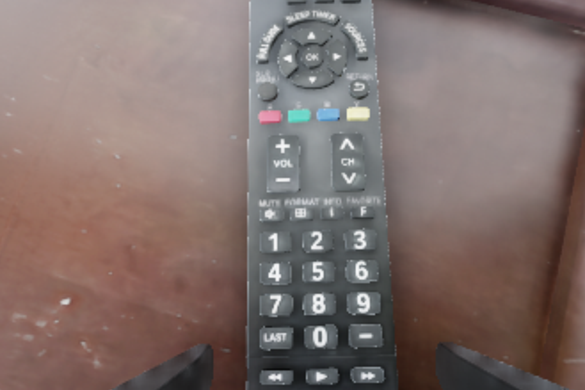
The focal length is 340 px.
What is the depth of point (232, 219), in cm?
14.6
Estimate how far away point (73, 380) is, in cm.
13.5
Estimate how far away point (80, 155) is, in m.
0.152
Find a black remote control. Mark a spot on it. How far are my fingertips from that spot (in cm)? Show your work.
Where the fingertips would meet: at (324, 362), depth ≈ 10.6 cm
Black remote control: at (313, 355), depth ≈ 11.1 cm
Forward = object depth - fingertip depth = 11.1 - 10.6 = 0.5 cm
Right of the fingertips ≈ -0.3 cm
Down from the fingertips ≈ 0.0 cm
Distance = √(forward² + right² + down²) = √(0.5² + (-0.3)² + 0.0²) = 0.6 cm
